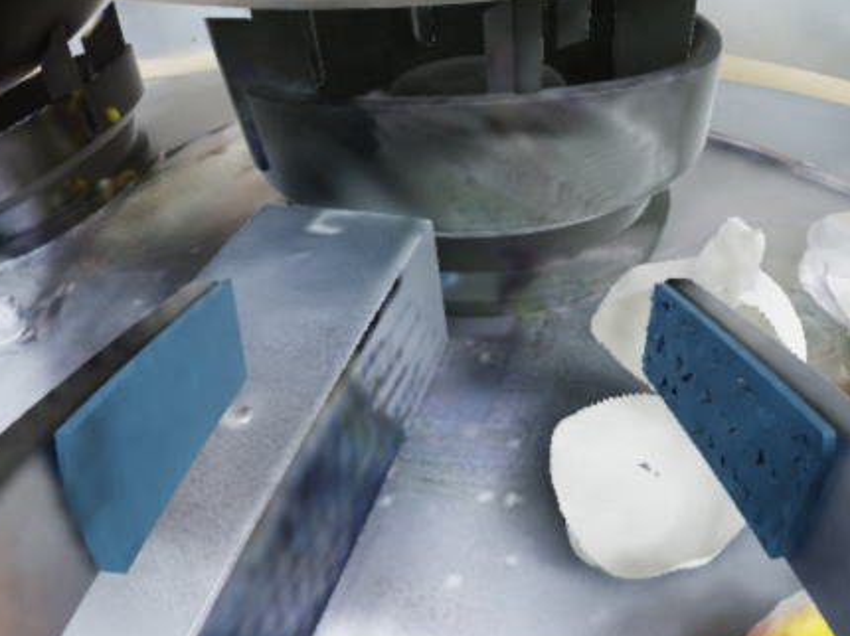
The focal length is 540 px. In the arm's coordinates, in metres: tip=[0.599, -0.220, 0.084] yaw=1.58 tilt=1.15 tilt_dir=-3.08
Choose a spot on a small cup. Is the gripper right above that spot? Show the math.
Small cup: at (2, 313)
Where the gripper would land: (475, 567)
Error right in the image ≈ -0.328 m
Error up in the image ≈ 0.148 m
Image right, in the arm's axes = (cos(yaw), sin(yaw)) = (cos(1.58), sin(1.58)) = (-0.009, 1.000)
Image up, in the arm's axes = (-sin(yaw), cos(yaw)) = (-1.000, -0.009)
Move = error right * image right + error up * image up = -0.328 * (-0.009, 1.000) + 0.148 * (-1.000, -0.009) = (-0.145, -0.329) m
New position = tip + move = (0.599, -0.220) + (-0.145, -0.329) = (0.454, -0.549) m
Distance to move = sqrt((-0.145)^2 + (-0.329)^2) = 0.360 m
Lined up (within 0.02 m)? 0.360 >= 0.02, so no
